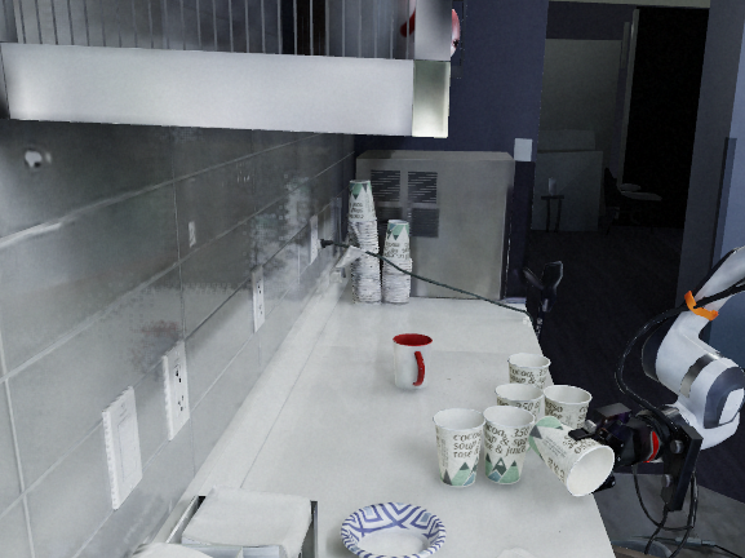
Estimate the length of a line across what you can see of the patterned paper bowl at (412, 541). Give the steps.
Physical span ≈ 14.8 cm
Edges: (340, 537), (446, 537)
Span in pixels = 446 − 340 = 106 px
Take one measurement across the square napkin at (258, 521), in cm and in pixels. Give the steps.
Physical span ≈ 13.7 cm
Edges: (196, 511), (307, 530)
Span in pixels = √((307 − 196)² + (530 − 511)²) = 113 px
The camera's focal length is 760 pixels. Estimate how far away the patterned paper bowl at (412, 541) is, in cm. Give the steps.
Distance from the camera = focal length × physical span ÷ span in pixels = 760 × 14.8 ÷ 106 = 106.1 cm
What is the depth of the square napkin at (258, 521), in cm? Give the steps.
Distance from the camera = focal length × physical span ÷ span in pixels = 760 × 13.7 ÷ 113 = 92.1 cm
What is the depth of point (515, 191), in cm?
232.8
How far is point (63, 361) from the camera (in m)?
0.679
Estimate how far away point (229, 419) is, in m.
1.234
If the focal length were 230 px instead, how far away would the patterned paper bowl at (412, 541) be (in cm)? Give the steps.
Distance from the camera = focal length × physical span ÷ span in pixels = 230 × 14.8 ÷ 106 = 32.1 cm
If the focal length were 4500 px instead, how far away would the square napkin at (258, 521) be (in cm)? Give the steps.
Distance from the camera = focal length × physical span ÷ span in pixels = 4500 × 13.7 ÷ 113 = 545.6 cm
